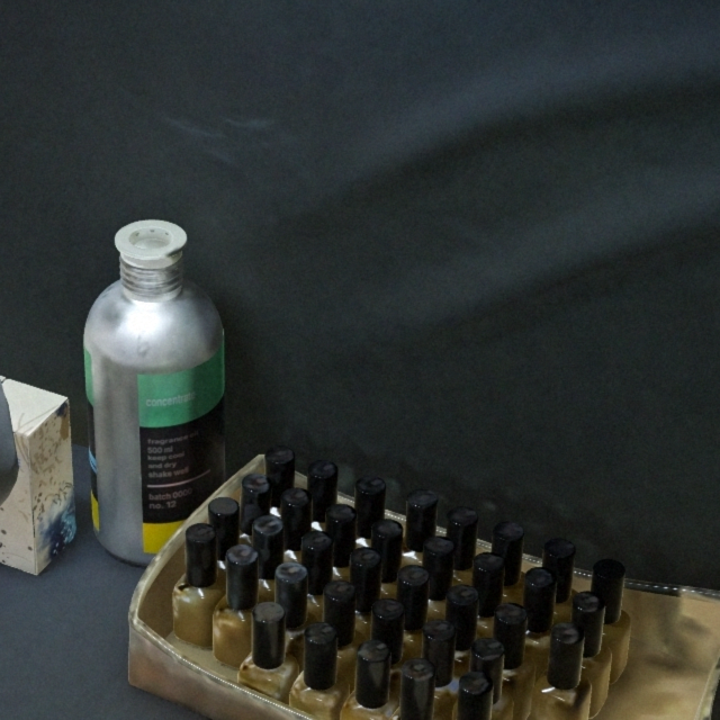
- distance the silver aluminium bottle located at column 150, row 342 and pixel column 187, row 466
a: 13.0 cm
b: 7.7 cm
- b: 7.7 cm
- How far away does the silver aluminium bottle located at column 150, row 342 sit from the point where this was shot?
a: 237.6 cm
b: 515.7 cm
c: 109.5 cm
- c: 109.5 cm
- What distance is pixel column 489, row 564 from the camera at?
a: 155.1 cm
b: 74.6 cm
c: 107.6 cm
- c: 107.6 cm
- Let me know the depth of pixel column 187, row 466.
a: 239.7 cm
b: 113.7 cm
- b: 113.7 cm
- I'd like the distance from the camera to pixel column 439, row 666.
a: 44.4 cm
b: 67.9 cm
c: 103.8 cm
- c: 103.8 cm
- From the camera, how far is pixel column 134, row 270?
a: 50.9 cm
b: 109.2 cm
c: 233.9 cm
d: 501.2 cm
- b: 109.2 cm
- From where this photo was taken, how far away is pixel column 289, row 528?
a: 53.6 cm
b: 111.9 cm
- b: 111.9 cm
